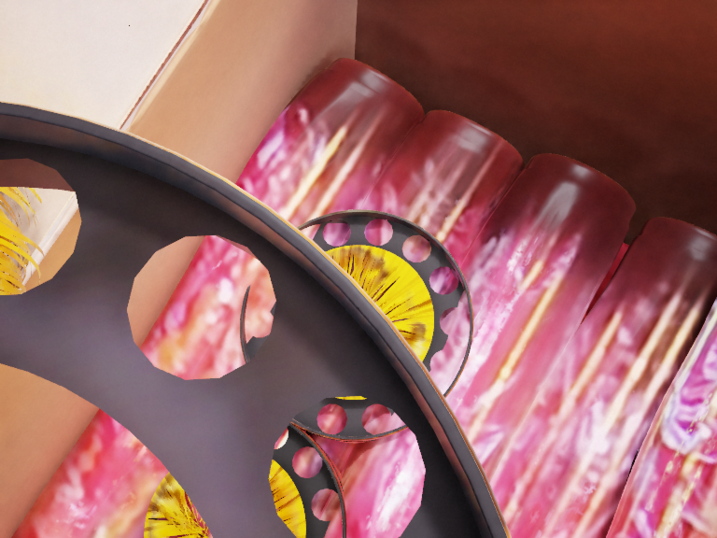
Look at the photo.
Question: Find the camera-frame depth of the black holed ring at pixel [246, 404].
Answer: About 10.3 centimetres

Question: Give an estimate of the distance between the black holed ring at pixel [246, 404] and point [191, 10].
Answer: About 29.6 centimetres

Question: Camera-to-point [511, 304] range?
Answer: About 51.6 centimetres

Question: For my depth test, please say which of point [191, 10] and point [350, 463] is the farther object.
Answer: Point [350, 463]

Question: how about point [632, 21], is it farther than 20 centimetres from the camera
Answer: Yep

